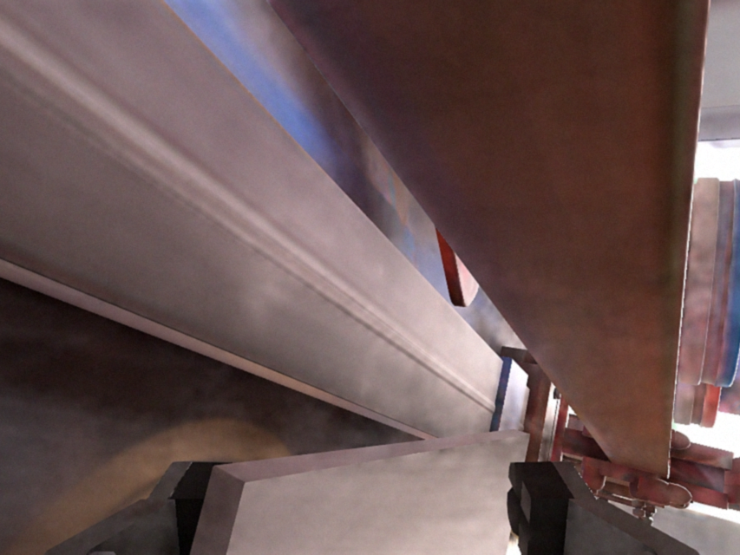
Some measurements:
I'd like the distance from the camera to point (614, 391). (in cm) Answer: 18 centimetres
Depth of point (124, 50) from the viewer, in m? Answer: 0.12 metres
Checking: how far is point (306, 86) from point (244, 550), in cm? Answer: 19 centimetres
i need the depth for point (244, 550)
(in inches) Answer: 4 inches
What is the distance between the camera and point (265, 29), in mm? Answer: 208 millimetres
